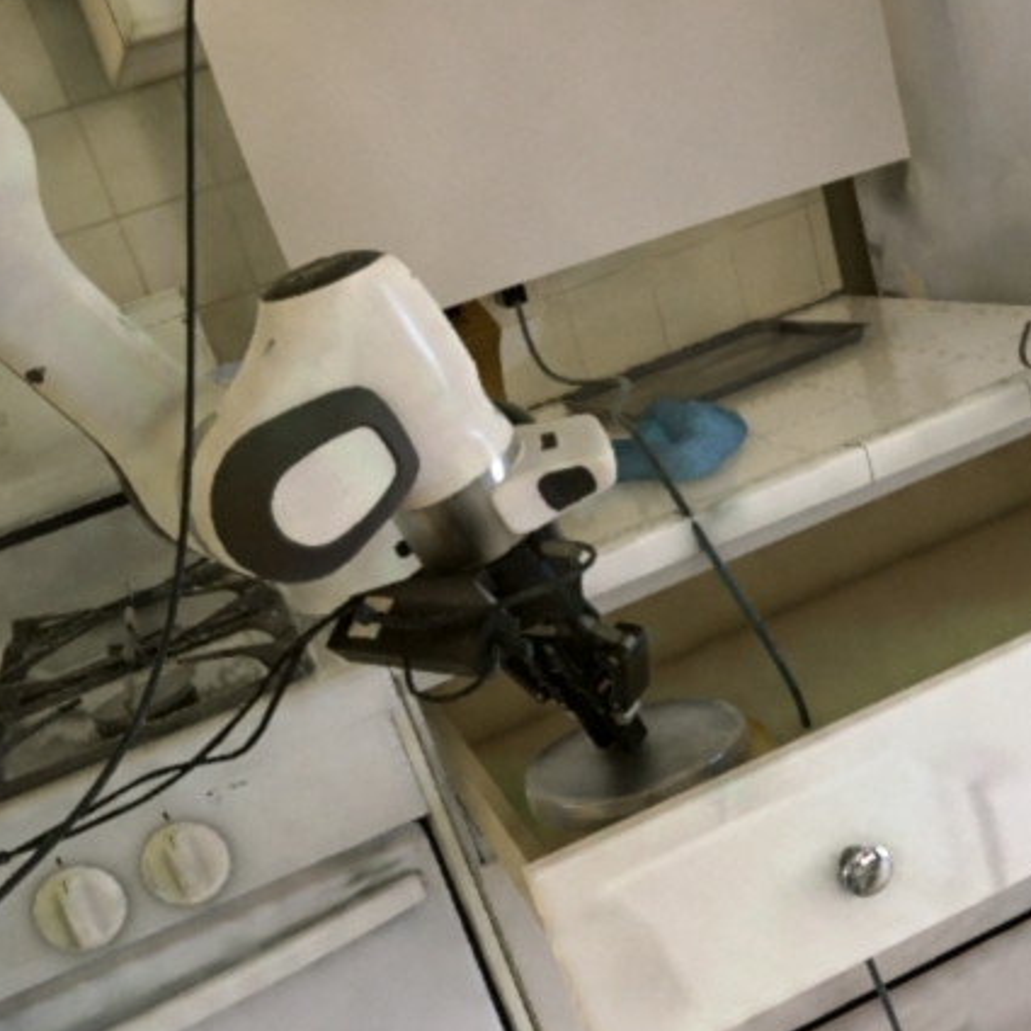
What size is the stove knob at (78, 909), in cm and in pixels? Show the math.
Physical size ~ 5.7 cm
Edge pixels: (48, 939), (111, 877)
Size in pixels = sqrt((111 - 48)**2 + (939 - 877)**2) = 88 px
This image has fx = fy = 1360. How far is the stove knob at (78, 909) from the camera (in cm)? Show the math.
Depth = focal length * physical size / size in pixels = 1360 * 5.7 / 88 = 88.1 cm
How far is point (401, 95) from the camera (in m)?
1.158
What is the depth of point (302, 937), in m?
0.965
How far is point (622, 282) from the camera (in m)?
1.634
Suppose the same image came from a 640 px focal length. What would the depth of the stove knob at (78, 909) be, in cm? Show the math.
Depth = focal length * physical size / size in pixels = 640 * 5.7 / 88 = 41.5 cm
